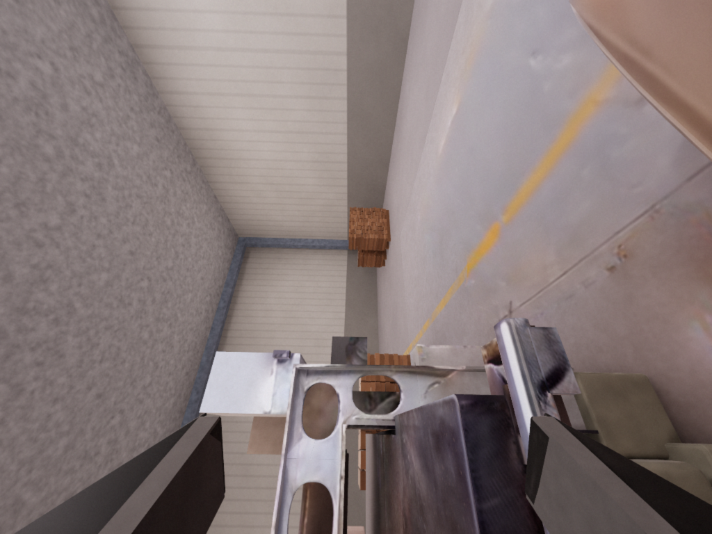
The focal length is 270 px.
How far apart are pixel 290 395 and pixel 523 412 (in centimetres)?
70.0

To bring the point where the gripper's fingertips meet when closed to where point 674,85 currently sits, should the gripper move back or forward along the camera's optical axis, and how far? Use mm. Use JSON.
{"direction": "forward", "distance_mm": 124}

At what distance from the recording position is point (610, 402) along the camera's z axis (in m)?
0.82

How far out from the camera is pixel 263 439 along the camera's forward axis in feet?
3.41

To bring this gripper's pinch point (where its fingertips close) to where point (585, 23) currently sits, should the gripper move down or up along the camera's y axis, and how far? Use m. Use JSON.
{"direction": "up", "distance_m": 0.349}

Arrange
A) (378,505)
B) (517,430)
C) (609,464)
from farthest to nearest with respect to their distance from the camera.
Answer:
(378,505)
(517,430)
(609,464)

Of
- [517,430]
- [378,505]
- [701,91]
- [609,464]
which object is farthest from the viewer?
[378,505]

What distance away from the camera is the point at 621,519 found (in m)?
0.05

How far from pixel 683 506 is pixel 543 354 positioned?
0.25 meters

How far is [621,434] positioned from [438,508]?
0.80 metres

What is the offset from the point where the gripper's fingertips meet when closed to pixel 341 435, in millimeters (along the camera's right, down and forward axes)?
(-48, 440, 693)

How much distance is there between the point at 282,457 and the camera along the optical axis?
72.8 cm

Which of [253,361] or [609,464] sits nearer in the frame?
[609,464]

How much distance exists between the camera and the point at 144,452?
0.223ft

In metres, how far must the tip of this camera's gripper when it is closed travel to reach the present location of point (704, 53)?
0.35

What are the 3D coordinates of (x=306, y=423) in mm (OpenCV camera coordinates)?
(-197, 620, 1071)

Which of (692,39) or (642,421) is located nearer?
(692,39)

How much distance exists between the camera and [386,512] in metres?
0.81

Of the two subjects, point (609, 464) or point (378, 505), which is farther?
point (378, 505)

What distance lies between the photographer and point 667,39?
22.9 cm

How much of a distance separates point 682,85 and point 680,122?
2.9 cm

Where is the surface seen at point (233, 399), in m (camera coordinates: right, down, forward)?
(-0.403, 0.435, 0.885)

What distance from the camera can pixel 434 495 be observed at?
0.37m

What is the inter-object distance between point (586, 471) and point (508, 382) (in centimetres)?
25.5

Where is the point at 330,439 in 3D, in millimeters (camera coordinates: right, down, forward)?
(-74, 502, 787)

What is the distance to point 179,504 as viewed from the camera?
62mm

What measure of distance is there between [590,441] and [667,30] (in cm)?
35.5
